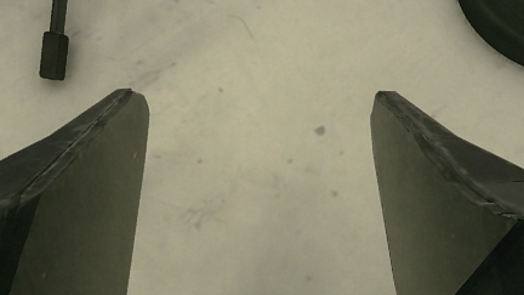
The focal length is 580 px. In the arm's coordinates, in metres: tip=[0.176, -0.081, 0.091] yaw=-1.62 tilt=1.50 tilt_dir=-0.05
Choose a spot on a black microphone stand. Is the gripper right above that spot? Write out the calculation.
Black microphone stand: at (57, 40)
Going straight down, the gripper lands at: (270, 229)
Gap right in the image ≈ -0.099 m
Gap up in the image ≈ 0.089 m
Image right, in the arm's axes = (cos(yaw), sin(yaw)) = (cos(-1.62), sin(-1.62)) = (-0.049, -0.999)
Image up, in the arm's axes = (-sin(yaw), cos(yaw)) = (0.999, -0.049)
Move = gap right × image right + gap up × image up = -0.099 × (-0.049, -0.999) + 0.089 × (0.999, -0.049) = (0.094, 0.095) m
Goal = tip + move = (0.176, -0.081) + (0.094, 0.095) = (0.270, 0.014) m
Distance to move = √(0.094² + 0.095²) = 0.134 m
Lined up (within 0.02 m)? 0.134 ≥ 0.02, so no
